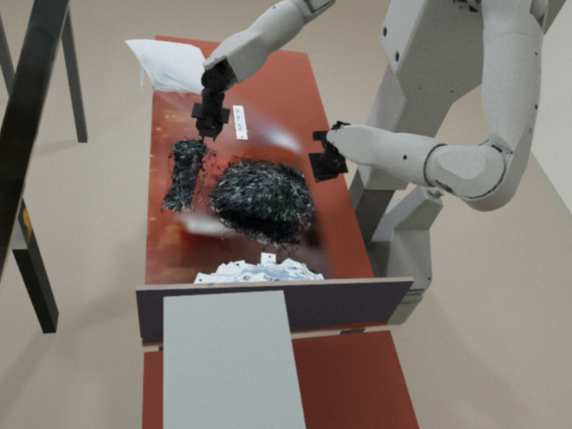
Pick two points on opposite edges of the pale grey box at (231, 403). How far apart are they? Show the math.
True size ~ 23.1 cm
Endpoints: (163, 407), (301, 399)
Apparent size = sqrt((301 - 163)**2 + (407 - 399)**2) = 138 px
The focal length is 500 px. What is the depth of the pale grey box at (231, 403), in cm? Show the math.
Distance from the camera = focal length * true size / apparent size = 500 * 23.1 / 138 = 83.7 cm
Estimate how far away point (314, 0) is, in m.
1.48
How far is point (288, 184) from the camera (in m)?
1.51
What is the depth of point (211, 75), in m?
1.31
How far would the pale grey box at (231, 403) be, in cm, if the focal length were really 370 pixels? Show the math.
Distance from the camera = focal length * true size / apparent size = 370 * 23.1 / 138 = 61.9 cm
